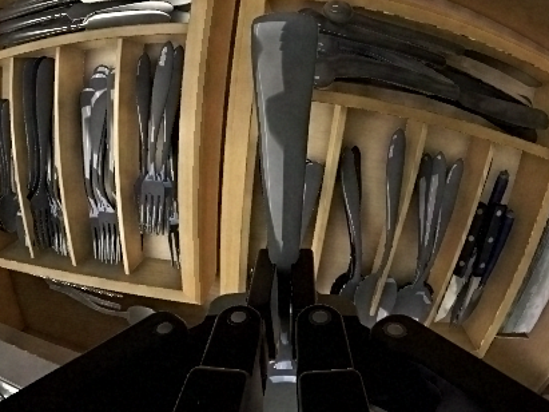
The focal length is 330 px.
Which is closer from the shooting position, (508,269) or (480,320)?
(508,269)

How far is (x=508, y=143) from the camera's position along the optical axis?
0.739ft

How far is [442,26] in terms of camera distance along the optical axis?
19.4cm

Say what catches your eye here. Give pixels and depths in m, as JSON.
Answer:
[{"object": "dark utensil", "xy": [342, 11], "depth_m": 0.186}, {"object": "knife", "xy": [488, 245], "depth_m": 0.285}]

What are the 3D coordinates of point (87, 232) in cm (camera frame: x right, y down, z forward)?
(-20.9, 2.4, 32.6)

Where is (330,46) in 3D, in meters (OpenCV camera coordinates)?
(0.038, -0.116, 0.216)

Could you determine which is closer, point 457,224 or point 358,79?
point 358,79

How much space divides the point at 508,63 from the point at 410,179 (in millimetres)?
145

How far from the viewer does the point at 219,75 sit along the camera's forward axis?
10.28 inches

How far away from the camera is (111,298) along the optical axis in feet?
1.249

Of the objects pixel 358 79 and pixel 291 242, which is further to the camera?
pixel 358 79

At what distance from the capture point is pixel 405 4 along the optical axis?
0.192 metres

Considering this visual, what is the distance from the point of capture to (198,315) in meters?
0.378

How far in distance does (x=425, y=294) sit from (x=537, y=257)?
13.8 centimetres

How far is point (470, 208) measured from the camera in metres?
0.259

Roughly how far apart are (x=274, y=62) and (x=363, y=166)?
0.211 meters

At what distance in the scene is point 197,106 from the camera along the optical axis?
0.233m

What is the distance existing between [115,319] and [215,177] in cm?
25.5
